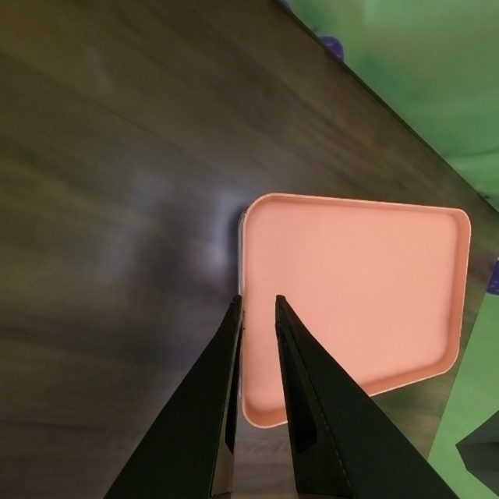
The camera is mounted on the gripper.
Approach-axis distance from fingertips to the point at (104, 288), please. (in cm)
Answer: 4.3 centimetres.
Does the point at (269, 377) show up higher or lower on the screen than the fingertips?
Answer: Lower.
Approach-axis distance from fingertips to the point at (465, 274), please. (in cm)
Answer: 9.5 centimetres.
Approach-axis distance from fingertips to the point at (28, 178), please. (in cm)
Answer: 8.1 centimetres.
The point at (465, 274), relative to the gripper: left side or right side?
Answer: Right.
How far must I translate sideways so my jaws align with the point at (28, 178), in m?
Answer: 0.194 metres left.
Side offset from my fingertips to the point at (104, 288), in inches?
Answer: 5.8 inches left.
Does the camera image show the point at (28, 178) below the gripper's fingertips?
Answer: No.
